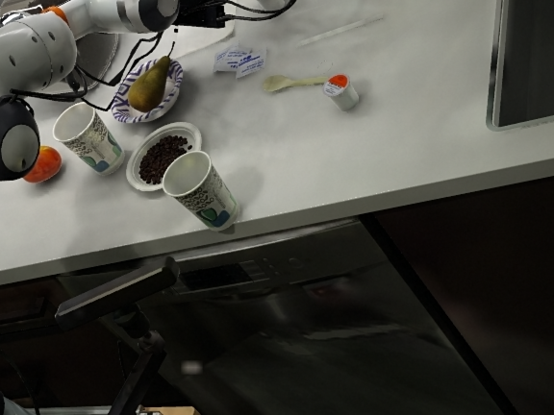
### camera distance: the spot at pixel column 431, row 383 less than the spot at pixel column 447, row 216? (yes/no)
No

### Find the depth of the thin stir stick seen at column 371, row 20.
2.3 metres

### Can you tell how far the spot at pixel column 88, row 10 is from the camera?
2.2 metres

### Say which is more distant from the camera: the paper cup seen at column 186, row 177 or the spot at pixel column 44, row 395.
The spot at pixel column 44, row 395

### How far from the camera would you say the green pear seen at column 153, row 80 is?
2.4 metres

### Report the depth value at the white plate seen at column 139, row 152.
2.3 metres

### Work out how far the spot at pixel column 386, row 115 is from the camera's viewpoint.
2.1 metres

